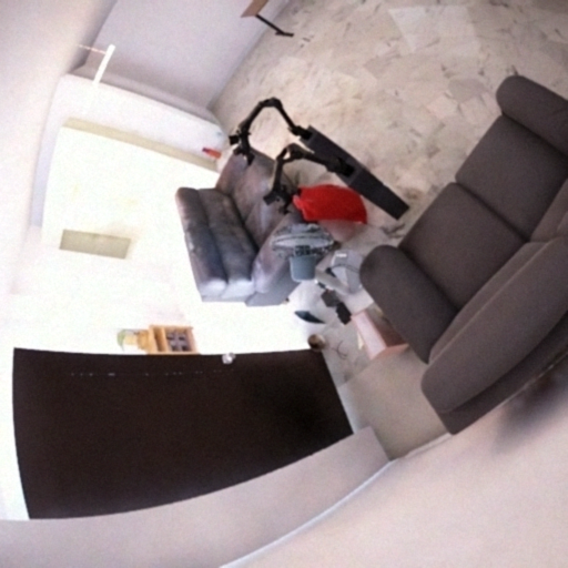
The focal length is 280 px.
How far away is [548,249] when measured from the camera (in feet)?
1.806

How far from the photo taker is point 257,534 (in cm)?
88.4

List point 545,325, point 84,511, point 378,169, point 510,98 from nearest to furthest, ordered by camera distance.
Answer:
point 545,325 < point 84,511 < point 510,98 < point 378,169

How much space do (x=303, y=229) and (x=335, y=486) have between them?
4.851ft

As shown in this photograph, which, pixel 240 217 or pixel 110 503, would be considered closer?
pixel 110 503

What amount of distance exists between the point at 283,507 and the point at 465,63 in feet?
10.519

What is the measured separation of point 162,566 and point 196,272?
1.805m

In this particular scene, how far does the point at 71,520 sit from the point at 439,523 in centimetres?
116.7

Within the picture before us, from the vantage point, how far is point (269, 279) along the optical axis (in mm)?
2026

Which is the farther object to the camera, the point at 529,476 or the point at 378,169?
the point at 378,169

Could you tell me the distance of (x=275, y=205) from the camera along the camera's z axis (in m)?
2.159

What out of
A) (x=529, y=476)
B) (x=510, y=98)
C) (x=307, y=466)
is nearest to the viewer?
(x=529, y=476)

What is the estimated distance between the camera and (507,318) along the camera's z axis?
0.607m

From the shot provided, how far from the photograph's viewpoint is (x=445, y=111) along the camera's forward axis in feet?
5.207

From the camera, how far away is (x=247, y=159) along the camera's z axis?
5.185 feet

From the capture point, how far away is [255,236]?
2.291 m

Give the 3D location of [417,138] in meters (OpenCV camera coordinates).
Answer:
(1.016, -1.109, 1.767)

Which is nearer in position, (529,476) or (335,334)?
(529,476)

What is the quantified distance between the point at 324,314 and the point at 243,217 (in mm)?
1133

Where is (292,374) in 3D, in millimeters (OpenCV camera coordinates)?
(58, 628, 1882)

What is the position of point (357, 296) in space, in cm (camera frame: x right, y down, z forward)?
(45.7, 7.9, 169.8)

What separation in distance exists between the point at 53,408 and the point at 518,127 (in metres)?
2.531

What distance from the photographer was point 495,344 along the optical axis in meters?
0.622
